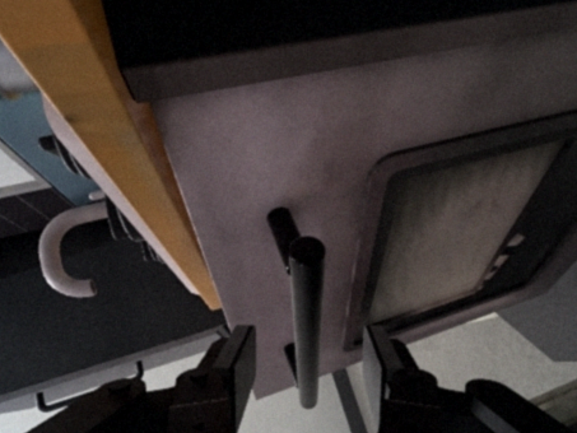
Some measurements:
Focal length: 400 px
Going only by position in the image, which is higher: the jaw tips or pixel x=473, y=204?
Pixel x=473, y=204.

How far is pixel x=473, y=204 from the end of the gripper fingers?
16.6 cm.

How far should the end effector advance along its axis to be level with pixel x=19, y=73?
10.0 cm.

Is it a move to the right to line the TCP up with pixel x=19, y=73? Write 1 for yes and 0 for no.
0

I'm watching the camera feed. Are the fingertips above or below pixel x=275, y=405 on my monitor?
Above.

